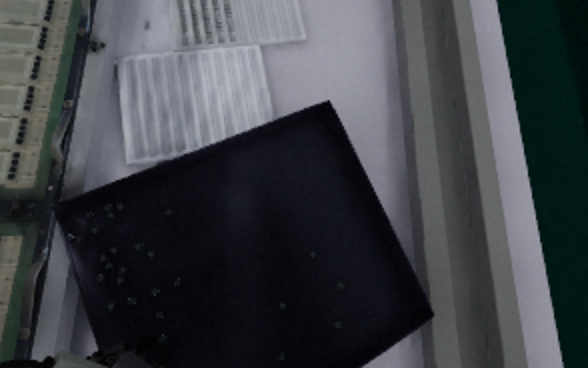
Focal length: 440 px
how far the long grey rail at (465, 351) from the shallow black parts bin at (227, 217)
Answer: 41.7 cm
What distance is the long grey rail at (465, 351) from the camera at?
Answer: 70.9 cm
Taking 28 cm as the threshold, is the shallow black parts bin at (227, 217) beyond it from the camera?
Answer: Yes
What's the camera depth reading for the spot at (81, 325)?
Answer: 64.3 cm
What's the distance to the spot at (91, 265) from the camera position?
Answer: 59.1 cm
